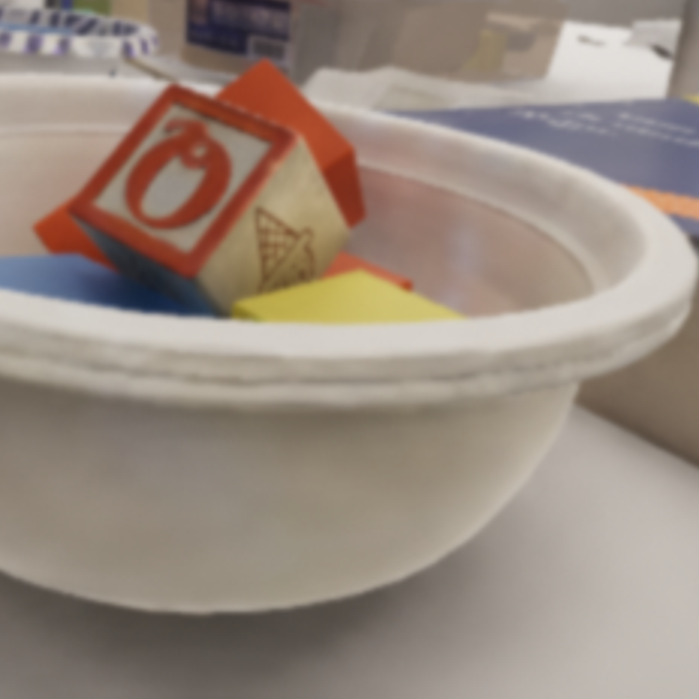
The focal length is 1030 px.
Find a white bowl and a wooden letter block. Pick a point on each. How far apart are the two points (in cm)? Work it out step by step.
White bowl: pixel (414, 465), depth: about 12.4 cm
Wooden letter block: pixel (197, 239), depth: about 15.7 cm
Difference across the image: about 3.8 cm
Depth difference = 15.7 - 12.4 = 3.3 cm
Distance = sqrt(difference across the image^2 + depth difference^2) = sqrt(3.8^2 + 3.3^2) = 5.0 cm
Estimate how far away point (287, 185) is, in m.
0.162
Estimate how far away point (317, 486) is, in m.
0.120
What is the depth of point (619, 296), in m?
0.127
